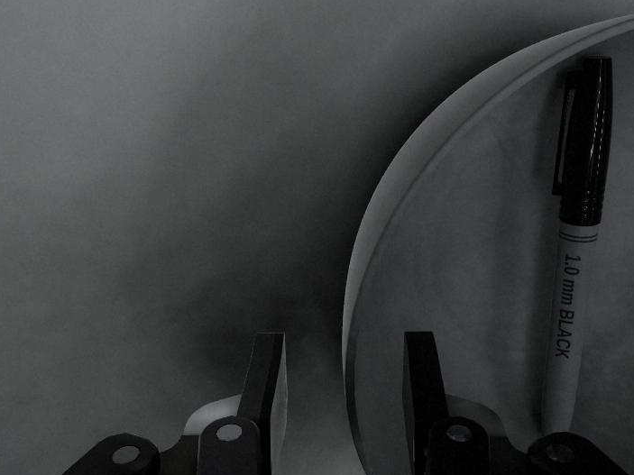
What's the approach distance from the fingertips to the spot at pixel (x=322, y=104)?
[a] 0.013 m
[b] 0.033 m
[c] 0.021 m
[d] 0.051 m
d
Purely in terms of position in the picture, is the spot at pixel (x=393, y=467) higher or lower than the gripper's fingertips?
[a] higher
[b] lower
b
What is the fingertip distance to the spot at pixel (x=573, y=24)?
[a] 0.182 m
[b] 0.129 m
b
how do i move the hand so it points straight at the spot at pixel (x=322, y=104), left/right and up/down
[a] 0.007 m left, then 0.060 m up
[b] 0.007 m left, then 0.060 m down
a
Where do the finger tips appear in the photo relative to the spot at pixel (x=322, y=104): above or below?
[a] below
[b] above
a
